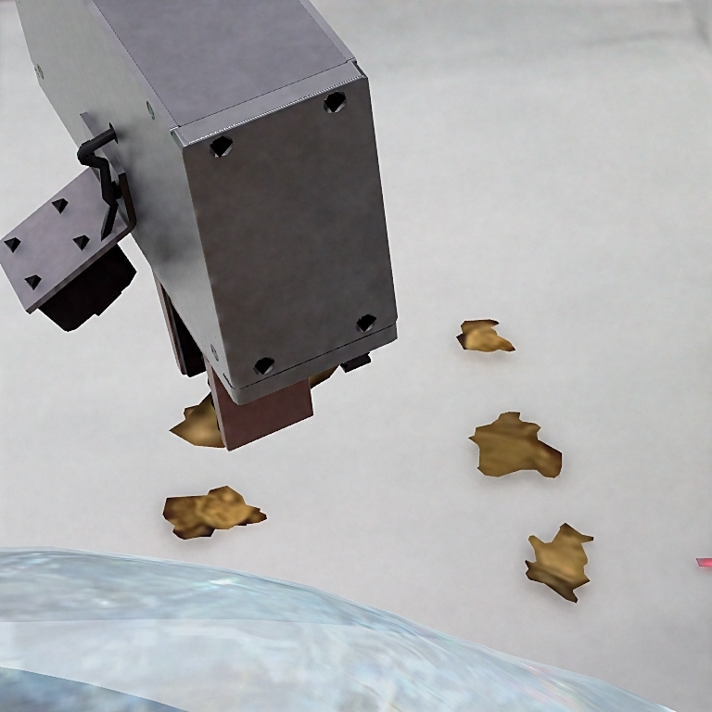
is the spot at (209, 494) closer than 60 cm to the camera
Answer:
No.
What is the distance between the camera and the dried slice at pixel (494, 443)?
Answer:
108.9 cm.
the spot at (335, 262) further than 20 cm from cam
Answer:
Yes.
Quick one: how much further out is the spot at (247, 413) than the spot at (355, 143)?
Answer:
12.0 cm.
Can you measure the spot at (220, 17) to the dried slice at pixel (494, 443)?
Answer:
65.1 cm.
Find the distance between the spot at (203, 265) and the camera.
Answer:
45.8 cm.
